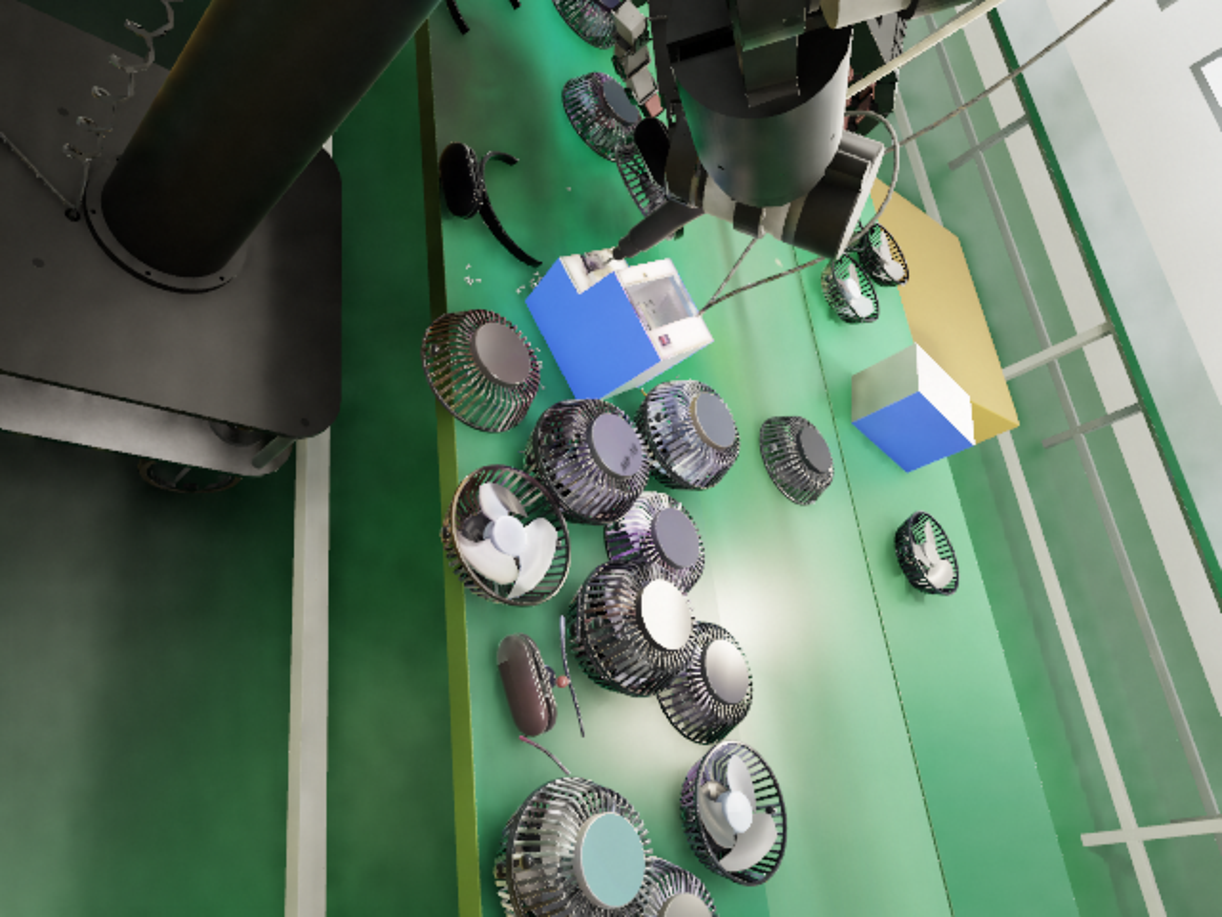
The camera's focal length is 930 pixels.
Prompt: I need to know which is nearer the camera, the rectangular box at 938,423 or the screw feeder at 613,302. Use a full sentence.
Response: Weighing the rectangular box at 938,423 against the screw feeder at 613,302 for camera distance, the nearer is the screw feeder.

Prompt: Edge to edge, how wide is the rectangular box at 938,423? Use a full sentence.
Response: The real width of the rectangular box at 938,423 is about 0.20 metres.

